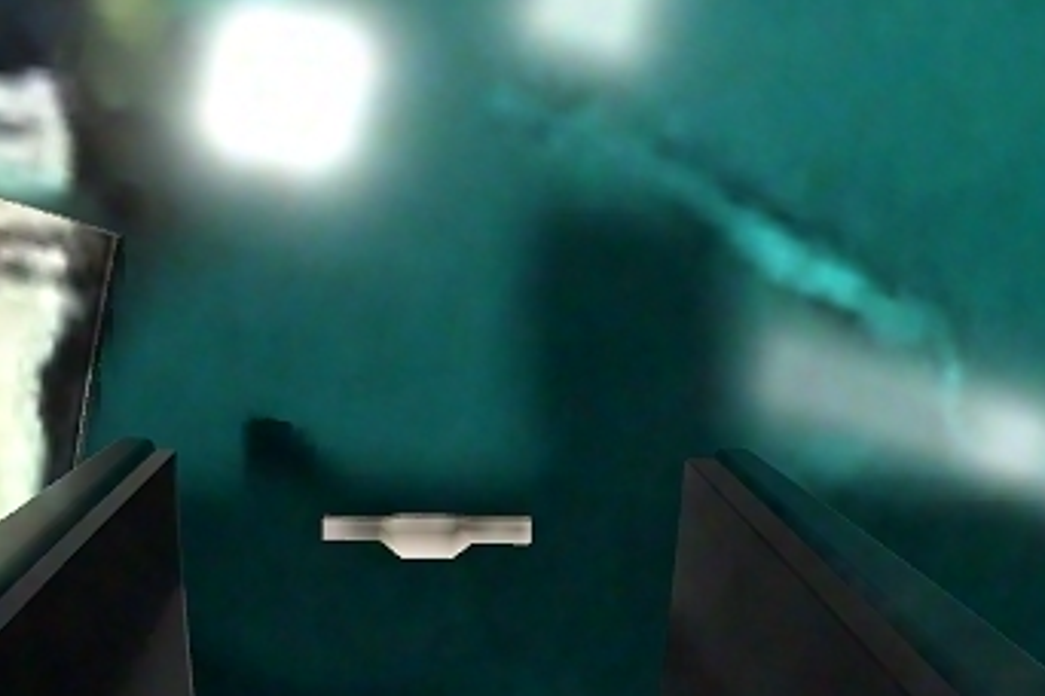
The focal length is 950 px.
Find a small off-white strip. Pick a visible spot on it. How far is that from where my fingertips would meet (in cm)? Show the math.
Where the fingertips would meet: pixel (432, 587), depth ≈ 9.5 cm
Small off-white strip: pixel (392, 529), depth ≈ 13.0 cm
Ahead = object depth − fingertip depth = 13.0 − 9.5 = 3.5 cm
Right of the fingertips ≈ -0.5 cm
Down from the fingertips ≈ -0.2 cm
Total distance = √(ahead² + right² + down²) = √(3.5² + (-0.5)² + (-0.2)²) = 3.5 cm
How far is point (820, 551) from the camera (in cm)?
6.4
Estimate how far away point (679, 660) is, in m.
0.09
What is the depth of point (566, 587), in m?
0.13
